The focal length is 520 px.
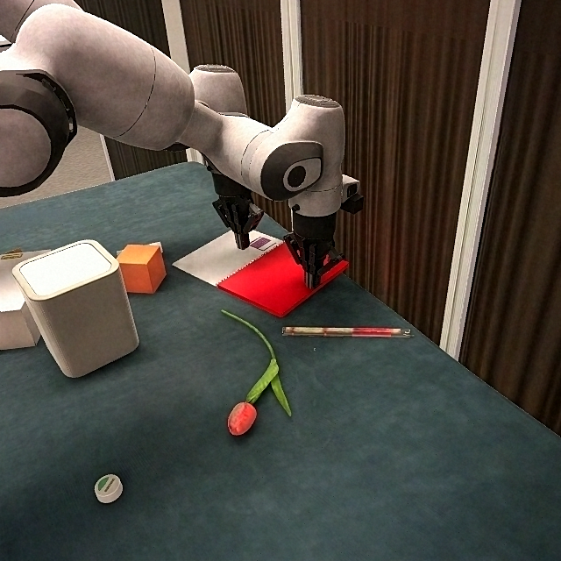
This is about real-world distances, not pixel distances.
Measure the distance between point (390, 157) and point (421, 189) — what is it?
0.096 metres

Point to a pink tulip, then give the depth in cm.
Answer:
(240, 423), 69.7 cm

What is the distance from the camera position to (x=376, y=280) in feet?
3.901

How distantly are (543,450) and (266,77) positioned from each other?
39.91 inches

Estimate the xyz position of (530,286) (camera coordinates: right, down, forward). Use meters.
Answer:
(0.382, 0.009, 0.795)

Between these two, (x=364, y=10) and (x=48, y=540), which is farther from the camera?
(x=364, y=10)

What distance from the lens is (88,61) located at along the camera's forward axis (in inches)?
19.19

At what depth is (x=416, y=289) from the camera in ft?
3.505

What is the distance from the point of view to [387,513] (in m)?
0.607

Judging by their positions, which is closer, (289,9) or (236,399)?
(236,399)

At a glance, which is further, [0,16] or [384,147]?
[384,147]

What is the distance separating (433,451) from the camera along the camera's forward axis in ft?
2.206

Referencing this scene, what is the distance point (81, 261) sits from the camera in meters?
0.818

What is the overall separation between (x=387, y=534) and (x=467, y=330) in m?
0.466

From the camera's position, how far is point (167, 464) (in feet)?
2.244

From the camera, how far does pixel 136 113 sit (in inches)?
21.17

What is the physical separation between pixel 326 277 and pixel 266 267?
12.7 centimetres

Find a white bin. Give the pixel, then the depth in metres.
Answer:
(65,298), 0.752 metres

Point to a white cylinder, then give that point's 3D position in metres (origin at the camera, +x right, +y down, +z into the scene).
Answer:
(105, 488), at (-0.216, 0.257, 0.643)

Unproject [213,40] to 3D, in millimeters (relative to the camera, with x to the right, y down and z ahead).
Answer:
(-183, -655, 1423)
